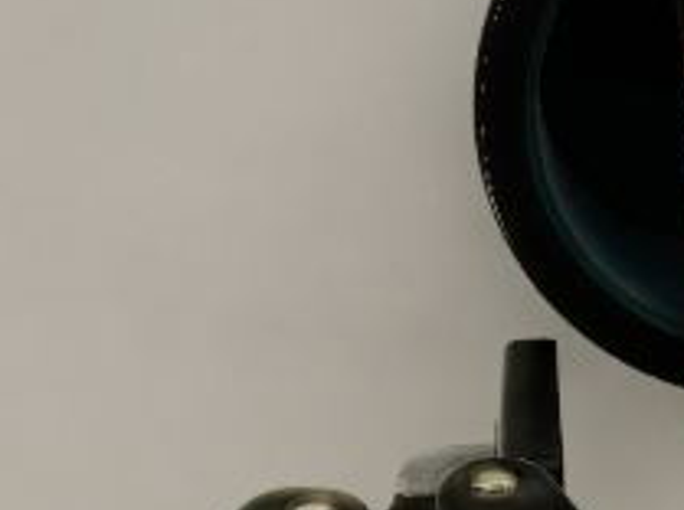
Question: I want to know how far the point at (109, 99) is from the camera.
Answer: About 301 mm

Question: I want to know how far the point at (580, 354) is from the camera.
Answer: About 298 mm

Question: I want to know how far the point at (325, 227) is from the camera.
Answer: About 300 mm

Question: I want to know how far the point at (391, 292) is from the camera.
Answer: About 302 mm

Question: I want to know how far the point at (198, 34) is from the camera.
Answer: About 293 mm

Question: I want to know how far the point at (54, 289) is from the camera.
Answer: About 316 mm

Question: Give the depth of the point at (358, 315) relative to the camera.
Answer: About 305 mm

